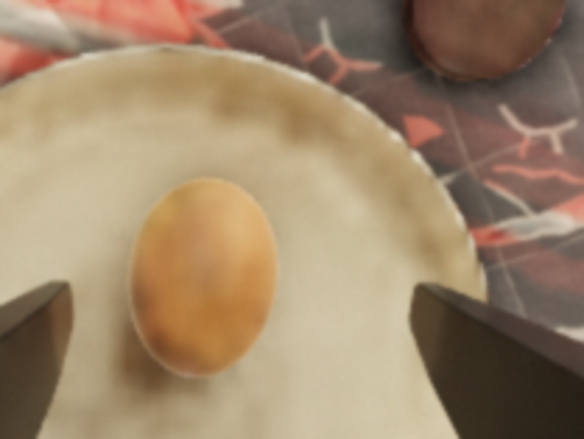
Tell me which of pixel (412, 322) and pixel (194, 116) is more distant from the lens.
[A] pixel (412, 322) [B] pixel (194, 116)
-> B
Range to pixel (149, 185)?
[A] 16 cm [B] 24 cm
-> A
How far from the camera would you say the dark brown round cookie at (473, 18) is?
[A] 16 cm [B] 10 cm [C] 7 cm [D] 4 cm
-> A
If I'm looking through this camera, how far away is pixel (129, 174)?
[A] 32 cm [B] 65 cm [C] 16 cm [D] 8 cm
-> C
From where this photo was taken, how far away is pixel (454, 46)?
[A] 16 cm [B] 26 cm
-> A
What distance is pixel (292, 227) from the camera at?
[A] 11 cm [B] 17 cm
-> B
